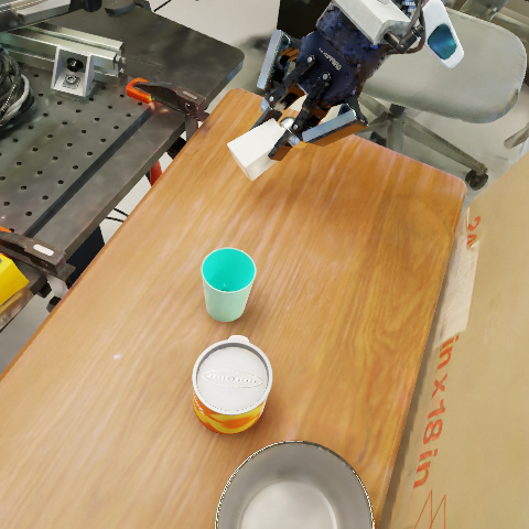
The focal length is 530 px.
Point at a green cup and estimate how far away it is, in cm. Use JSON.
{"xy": [220, 268], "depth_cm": 50.8}
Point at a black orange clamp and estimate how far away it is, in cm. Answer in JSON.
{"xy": [193, 114], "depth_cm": 64.5}
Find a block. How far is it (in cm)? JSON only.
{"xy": [255, 164], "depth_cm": 54.8}
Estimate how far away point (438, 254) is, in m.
0.626
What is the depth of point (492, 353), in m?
0.474
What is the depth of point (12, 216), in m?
0.532
